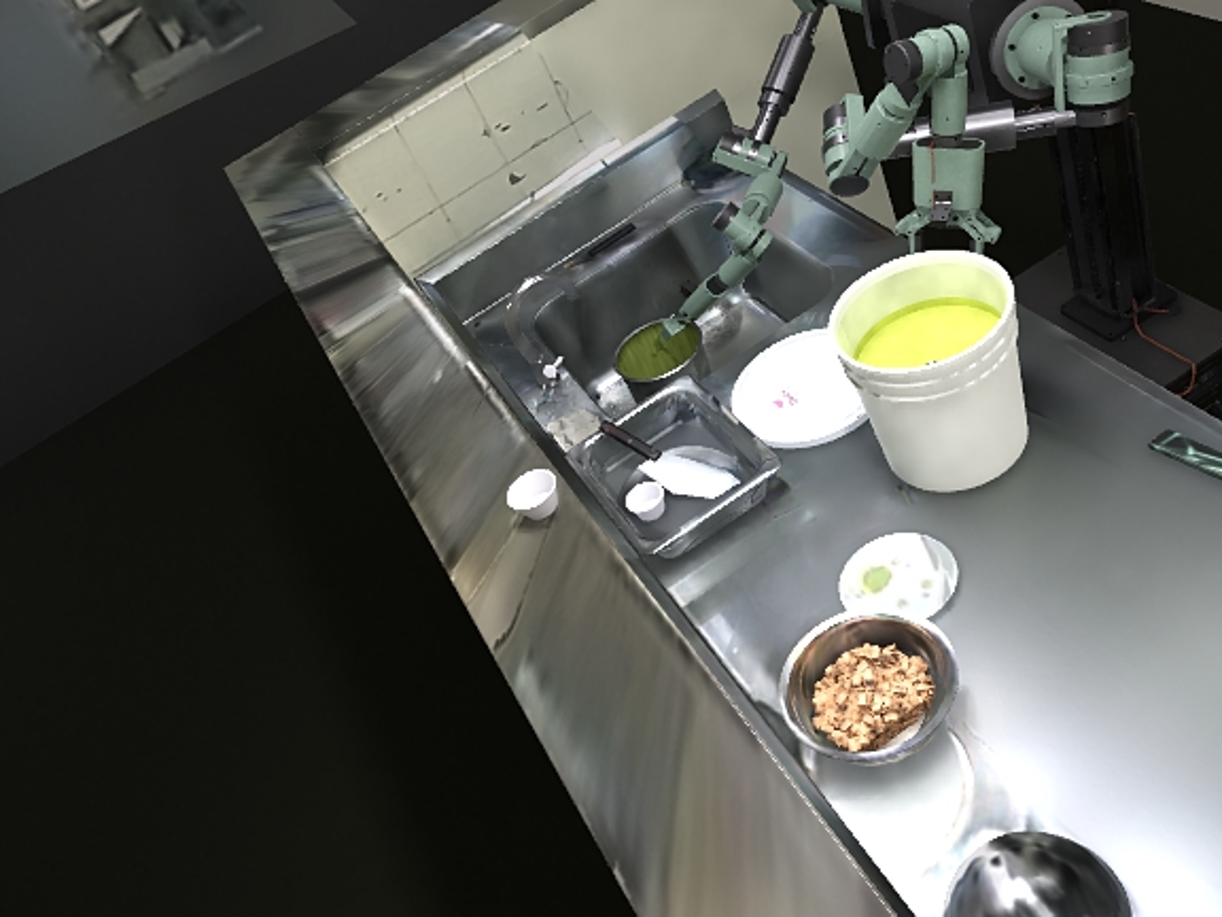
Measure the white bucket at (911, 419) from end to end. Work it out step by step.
Real size ~ 35.2 cm
Edge pixels: (913, 255), (947, 491)
Apparent size = sqrt((947 - 913)**2 + (491 - 255)**2) = 238 px
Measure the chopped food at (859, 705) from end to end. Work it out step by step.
Real size ~ 15.3 cm
Edge pixels: (827, 733), (917, 656)
Apparent size = sqrt((917 - 827)**2 + (733 - 656)**2) = 118 px
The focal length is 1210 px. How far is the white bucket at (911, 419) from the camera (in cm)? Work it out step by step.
Depth = focal length * real size / apparent size = 1210 * 35.2 / 238 = 179.0 cm
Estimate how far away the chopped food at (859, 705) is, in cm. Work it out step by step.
Depth = focal length * real size / apparent size = 1210 * 15.3 / 118 = 156.9 cm
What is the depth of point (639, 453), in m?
2.042
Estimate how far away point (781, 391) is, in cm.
207.5
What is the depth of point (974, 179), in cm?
172.6
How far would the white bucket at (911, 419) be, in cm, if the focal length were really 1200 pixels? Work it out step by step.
Depth = focal length * real size / apparent size = 1200 * 35.2 / 238 = 177.5 cm
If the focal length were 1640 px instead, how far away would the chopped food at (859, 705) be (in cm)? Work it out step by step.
Depth = focal length * real size / apparent size = 1640 * 15.3 / 118 = 212.6 cm
